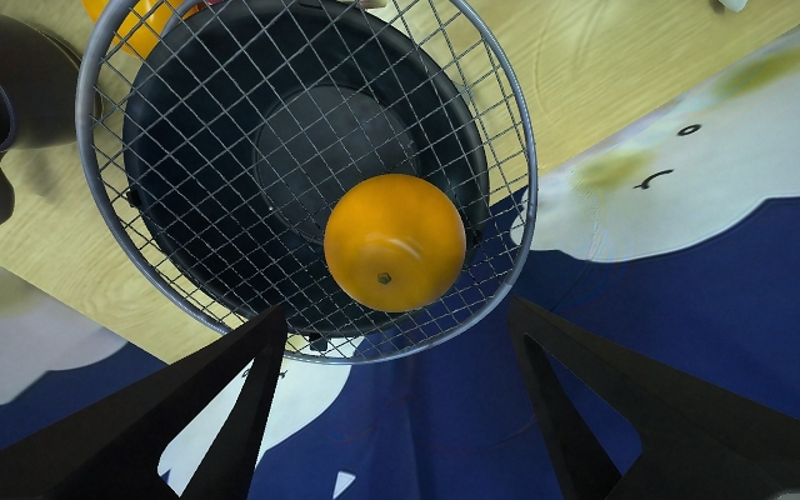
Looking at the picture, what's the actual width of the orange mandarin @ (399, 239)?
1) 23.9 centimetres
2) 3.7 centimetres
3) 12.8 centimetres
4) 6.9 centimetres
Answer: 4
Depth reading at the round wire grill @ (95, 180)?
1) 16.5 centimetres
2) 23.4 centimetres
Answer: 1
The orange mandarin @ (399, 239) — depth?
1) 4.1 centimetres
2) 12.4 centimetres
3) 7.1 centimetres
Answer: 2
